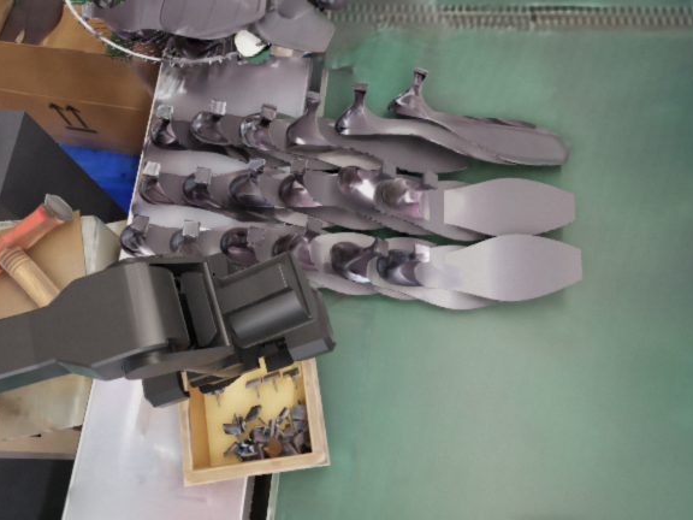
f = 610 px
Query: what is distance between the spot at (389, 325) and the grey sole seen at (213, 131)
Use cm.
Result: 32.2 cm
Query: what is distance between the red hammer seen at (13, 258) and the spot at (29, 308)
Use cm.
Result: 6.2 cm
Query: what is distance between the spot at (644, 305) and the spot at (426, 471)
Use cm.
Result: 31.7 cm
